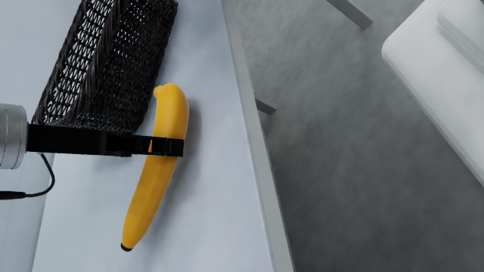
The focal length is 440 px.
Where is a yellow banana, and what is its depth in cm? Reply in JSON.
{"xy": [141, 202], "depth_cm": 45.1}
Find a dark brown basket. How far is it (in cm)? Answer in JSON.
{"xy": [139, 72], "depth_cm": 62.6}
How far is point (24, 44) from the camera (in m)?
1.139
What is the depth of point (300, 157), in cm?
147.2
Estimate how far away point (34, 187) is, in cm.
91.2
